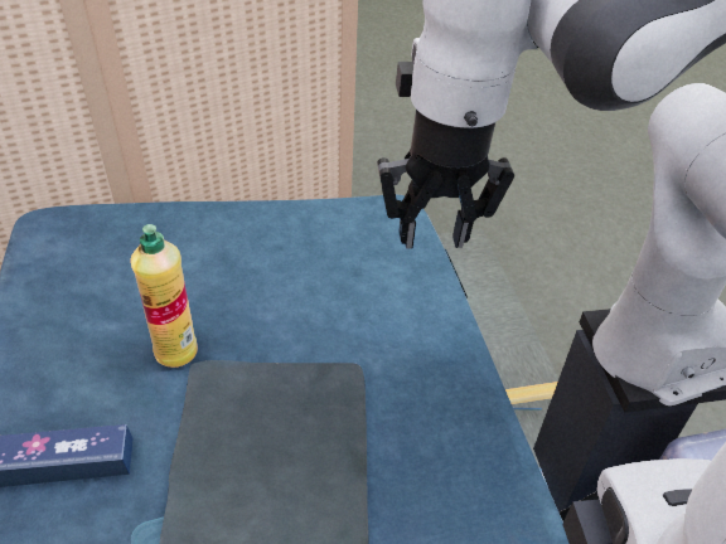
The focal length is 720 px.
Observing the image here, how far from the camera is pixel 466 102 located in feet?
2.010

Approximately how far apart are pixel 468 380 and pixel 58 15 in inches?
32.06

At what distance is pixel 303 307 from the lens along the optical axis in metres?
1.114

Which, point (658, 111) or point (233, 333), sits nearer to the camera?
point (658, 111)

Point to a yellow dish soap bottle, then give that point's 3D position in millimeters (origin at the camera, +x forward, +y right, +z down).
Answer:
[156, 291], at (914, -259, 25)

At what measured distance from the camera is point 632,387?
3.274ft

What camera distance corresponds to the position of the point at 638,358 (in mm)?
980

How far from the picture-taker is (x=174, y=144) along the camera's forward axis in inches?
52.56

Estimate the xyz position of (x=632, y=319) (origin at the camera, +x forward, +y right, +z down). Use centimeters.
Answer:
(96.5, 36.2, 6.4)

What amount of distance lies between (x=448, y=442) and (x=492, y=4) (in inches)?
23.01

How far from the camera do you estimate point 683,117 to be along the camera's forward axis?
828mm

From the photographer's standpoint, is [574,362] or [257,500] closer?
[257,500]

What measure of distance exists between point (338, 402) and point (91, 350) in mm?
363

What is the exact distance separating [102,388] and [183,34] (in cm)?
60.0

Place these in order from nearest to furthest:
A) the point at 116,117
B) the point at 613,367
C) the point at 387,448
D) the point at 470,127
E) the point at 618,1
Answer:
the point at 618,1 < the point at 470,127 < the point at 387,448 < the point at 613,367 < the point at 116,117

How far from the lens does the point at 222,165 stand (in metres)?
1.426

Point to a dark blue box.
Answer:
[87,457]

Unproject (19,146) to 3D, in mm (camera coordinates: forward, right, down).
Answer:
(1206, -567, -207)

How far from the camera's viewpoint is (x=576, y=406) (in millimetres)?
1128
